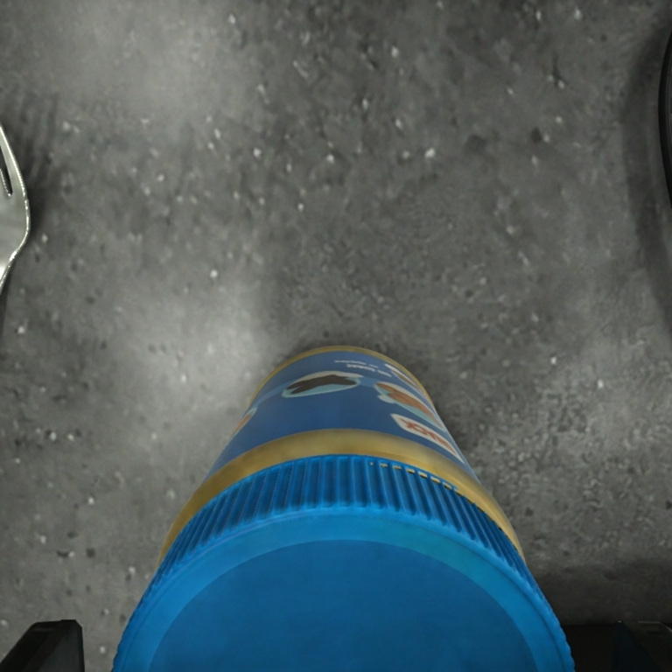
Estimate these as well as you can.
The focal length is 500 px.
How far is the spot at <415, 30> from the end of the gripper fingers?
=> 18.0 cm
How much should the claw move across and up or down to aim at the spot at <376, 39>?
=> right by 1.2 cm and up by 14.3 cm
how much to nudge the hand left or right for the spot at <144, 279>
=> left by 7.4 cm
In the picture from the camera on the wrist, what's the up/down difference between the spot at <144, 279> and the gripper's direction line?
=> up by 5.9 cm
